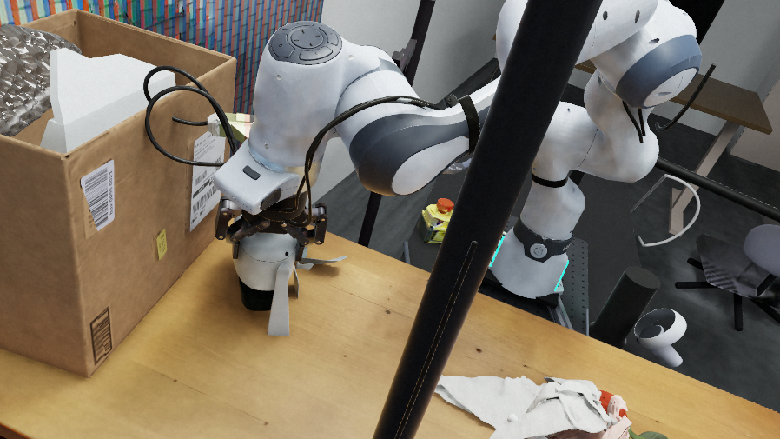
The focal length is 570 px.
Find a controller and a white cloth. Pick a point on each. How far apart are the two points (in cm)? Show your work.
Controller: pixel (664, 349), depth ≈ 112.5 cm
White cloth: pixel (540, 415), depth ≈ 69.8 cm
Offset across the image ≈ 38.3 cm
Depth offset = 112.5 − 69.8 = 42.7 cm
Distance = √(offset across the image² + depth offset²) = √(38.3² + 42.7²) = 57.4 cm
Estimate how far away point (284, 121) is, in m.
0.577
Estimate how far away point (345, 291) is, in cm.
96.0
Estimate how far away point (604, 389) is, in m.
0.905
